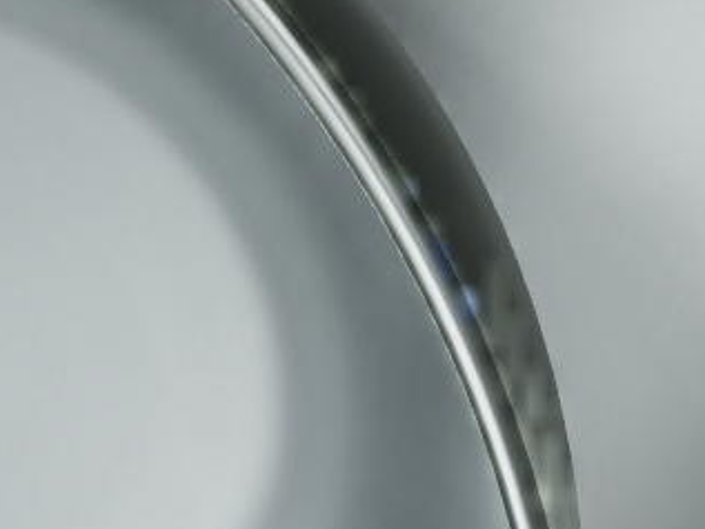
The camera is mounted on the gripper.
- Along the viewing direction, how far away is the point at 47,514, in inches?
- About 7.8 in
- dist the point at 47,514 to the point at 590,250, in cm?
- About 7.3 cm
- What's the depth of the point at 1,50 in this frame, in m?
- About 0.181 m
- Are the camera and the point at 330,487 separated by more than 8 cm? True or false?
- True
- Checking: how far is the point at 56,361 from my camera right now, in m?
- About 0.192 m
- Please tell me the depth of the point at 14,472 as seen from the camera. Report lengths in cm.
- About 19.9 cm
